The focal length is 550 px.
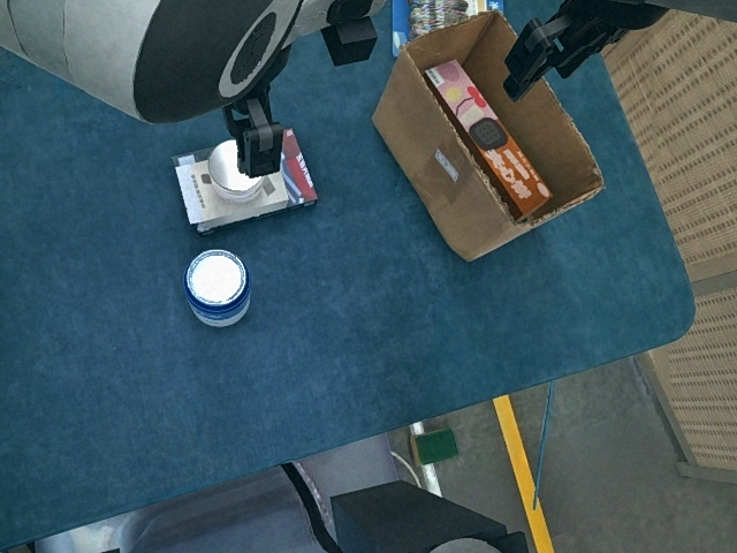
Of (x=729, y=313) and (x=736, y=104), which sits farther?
(x=729, y=313)

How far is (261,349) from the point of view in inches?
24.57

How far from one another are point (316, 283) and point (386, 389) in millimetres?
149

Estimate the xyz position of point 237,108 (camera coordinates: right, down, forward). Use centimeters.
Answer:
(-9.3, -11.9, 39.3)

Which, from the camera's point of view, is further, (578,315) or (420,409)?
(578,315)

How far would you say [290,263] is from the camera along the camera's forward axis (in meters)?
0.654

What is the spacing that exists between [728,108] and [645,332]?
599 millimetres

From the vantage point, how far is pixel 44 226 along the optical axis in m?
0.603

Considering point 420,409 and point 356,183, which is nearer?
point 420,409

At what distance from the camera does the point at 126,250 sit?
61.6 cm

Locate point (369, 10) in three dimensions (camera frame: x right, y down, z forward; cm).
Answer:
(0.0, -16.6, 34.6)

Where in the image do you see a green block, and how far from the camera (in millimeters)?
[427,442], 1350 millimeters

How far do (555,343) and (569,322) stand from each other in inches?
1.44

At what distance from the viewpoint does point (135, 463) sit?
57.0 centimetres

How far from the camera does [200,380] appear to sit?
1.976 ft

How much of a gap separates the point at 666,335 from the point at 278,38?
2.267 feet

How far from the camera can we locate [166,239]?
0.629 metres

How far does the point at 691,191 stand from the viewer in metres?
1.196
